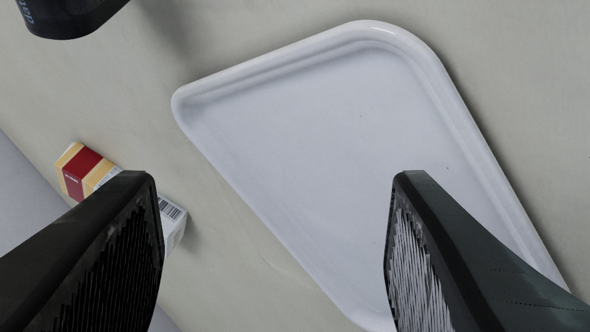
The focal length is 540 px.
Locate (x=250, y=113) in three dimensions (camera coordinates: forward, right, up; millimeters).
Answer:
(320, -26, 31)

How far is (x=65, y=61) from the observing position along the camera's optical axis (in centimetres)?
39.8

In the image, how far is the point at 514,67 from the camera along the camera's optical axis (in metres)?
0.21

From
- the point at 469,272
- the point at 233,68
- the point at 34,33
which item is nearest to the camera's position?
the point at 469,272

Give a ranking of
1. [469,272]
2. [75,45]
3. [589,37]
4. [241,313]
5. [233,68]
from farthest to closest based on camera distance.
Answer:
[241,313]
[75,45]
[233,68]
[589,37]
[469,272]

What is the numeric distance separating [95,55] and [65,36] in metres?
0.14

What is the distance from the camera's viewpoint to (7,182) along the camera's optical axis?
1.971 ft

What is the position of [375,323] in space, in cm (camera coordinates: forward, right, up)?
(43.8, 6.6, -12.8)

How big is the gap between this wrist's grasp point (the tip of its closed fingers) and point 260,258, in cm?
38.4

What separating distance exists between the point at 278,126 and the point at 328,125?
37 mm

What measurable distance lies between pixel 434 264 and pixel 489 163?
0.18 m

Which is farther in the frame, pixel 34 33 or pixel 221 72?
pixel 221 72

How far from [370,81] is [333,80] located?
2.0 cm

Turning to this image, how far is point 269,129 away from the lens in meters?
0.32

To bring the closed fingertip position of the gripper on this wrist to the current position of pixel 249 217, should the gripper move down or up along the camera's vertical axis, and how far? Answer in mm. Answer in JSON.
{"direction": "down", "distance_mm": 31}

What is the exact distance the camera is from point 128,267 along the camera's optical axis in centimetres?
8.6

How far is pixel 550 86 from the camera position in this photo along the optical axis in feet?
0.69

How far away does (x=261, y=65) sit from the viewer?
26.7 cm

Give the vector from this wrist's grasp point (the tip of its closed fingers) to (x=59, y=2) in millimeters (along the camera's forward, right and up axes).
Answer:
(120, -95, 79)

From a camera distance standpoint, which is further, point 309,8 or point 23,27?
point 23,27

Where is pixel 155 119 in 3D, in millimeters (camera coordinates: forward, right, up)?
(392, -102, 34)

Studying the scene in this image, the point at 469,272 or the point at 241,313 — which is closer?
the point at 469,272

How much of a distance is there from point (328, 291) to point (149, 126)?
190 mm

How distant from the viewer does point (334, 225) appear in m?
0.37

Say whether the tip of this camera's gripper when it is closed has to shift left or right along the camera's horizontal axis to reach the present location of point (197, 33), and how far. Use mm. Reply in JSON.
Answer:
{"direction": "left", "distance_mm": 49}

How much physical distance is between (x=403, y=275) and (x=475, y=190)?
19.4 cm

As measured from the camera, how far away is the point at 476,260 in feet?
0.22
